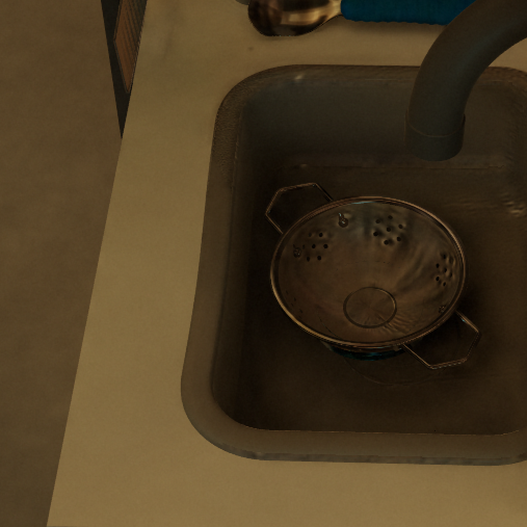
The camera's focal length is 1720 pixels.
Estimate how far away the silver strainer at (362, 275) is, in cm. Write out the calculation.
True size ≈ 9.9 cm
Edge pixels: (270, 258), (464, 294)
Size in pixels = √((464 − 270)² + (294 − 258)²) = 197 px
Depth = focal length × true size / size in pixels = 1720 × 9.9 / 197 = 86.4 cm
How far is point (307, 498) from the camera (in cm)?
72.4
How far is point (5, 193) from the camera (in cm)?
177.4
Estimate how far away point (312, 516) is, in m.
0.718
